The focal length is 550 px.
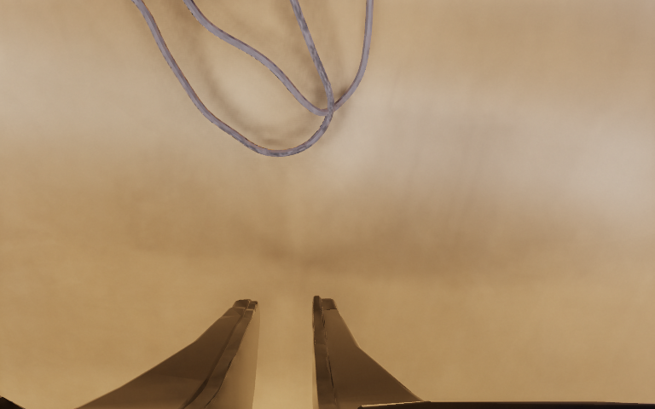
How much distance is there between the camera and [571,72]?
14.3 cm

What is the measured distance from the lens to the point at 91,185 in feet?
0.510

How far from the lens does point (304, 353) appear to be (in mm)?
185

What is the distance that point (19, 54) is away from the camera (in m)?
0.139

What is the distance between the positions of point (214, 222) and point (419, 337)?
77 mm

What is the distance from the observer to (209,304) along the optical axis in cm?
17.5

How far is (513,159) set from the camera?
0.505 feet

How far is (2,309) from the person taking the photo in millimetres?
175

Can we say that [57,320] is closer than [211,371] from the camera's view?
No

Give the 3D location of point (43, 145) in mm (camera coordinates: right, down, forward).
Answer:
(-77, -16, 150)

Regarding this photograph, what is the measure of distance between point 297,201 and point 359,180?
1.9 cm

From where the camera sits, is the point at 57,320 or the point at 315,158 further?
the point at 57,320

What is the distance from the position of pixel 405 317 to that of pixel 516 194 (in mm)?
53

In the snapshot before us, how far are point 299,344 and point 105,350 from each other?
0.064 meters

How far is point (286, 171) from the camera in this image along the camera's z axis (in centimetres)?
15.4

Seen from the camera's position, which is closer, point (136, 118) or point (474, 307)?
point (136, 118)

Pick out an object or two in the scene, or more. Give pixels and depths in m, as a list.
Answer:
- thin grey cable (246, 49): 0.122 m

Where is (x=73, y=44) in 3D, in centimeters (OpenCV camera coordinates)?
(-6.3, -4.0, 13.8)
